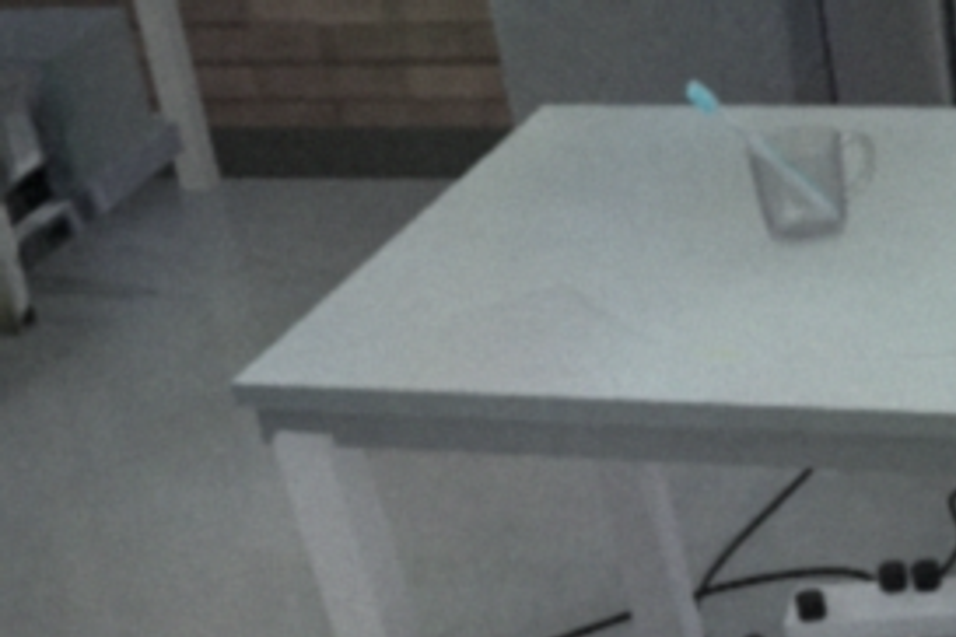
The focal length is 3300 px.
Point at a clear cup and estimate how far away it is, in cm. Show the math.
Pixel: (803, 176)
Edges: (803, 122), (833, 241)
Size in the image = sqrt((833 - 803)^2 + (241 - 122)^2) = 123 px
Real size ≈ 10.8 cm
Depth = focal length * real size / size in the image = 3300 * 10.8 / 123 = 289.8 cm
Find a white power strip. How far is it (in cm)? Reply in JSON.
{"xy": [866, 624], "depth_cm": 370.6}
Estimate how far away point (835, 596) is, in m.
3.760
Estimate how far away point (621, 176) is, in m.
2.989
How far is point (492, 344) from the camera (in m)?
2.693
